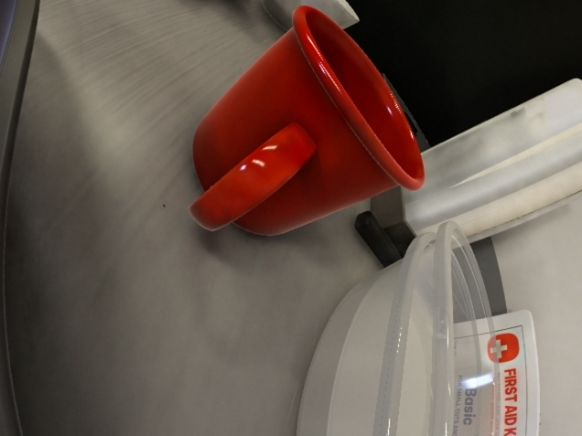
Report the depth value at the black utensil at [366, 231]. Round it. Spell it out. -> twenty-one centimetres
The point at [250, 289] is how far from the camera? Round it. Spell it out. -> twelve centimetres
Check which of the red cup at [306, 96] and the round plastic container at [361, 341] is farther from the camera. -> the round plastic container
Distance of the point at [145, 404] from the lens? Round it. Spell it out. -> seven centimetres
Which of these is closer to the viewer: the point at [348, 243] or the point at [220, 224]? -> the point at [220, 224]
